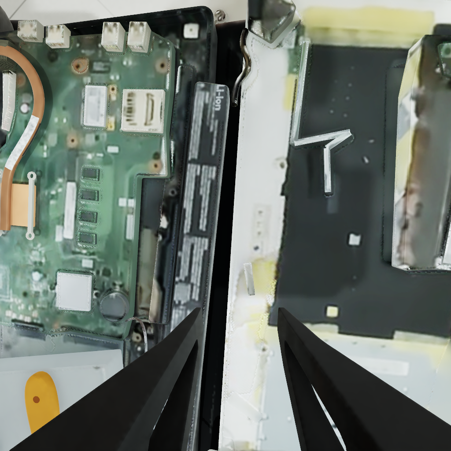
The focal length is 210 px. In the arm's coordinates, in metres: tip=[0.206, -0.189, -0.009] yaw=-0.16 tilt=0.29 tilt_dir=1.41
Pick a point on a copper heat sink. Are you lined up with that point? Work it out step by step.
Copper heat sink: pixel (22, 201)
Going straight down, the gripper lands at: (238, 292)
Error right in the picture ≈ -0.148 m
Error up in the picture ≈ 0.066 m
Picture right, in the arm's axes = (cos(yaw), sin(yaw)) = (cos(-0.16), sin(-0.16)) = (0.987, -0.159)
Picture up, in the arm's axes = (-sin(yaw), cos(yaw)) = (0.159, 0.987)
Move = error right · picture right + error up · picture up = -0.148 · (0.987, -0.159) + 0.066 · (0.159, 0.987) = (-0.136, 0.089) m
Goal = tip + move = (0.206, -0.189) + (-0.136, 0.089) = (0.070, -0.100) m
Distance to move = √((-0.136)² + 0.089²) = 0.163 m
Lined up (within 0.02 m)? 0.163 ≥ 0.02, so no
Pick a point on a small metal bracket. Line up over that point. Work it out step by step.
Small metal bracket: pixel (249, 267)
Going straight down, the gripper lands at: (238, 292)
Error right in the picture ≈ 0.007 m
Error up in the picture ≈ 0.018 m
Picture right, in the arm's axes = (cos(yaw), sin(yaw)) = (cos(-0.16), sin(-0.16)) = (0.987, -0.159)
Picture up, in the arm's axes = (-sin(yaw), cos(yaw)) = (0.159, 0.987)
Move = error right · picture right + error up · picture up = 0.007 · (0.987, -0.159) + 0.018 · (0.159, 0.987) = (0.010, 0.017) m
Goal = tip + move = (0.206, -0.189) + (0.010, 0.017) = (0.216, -0.172) m
Distance to move = √(0.010² + 0.017²) = 0.01972 m
Already lined up (within 0.02 m)? 0.01972 < 0.02, so yes
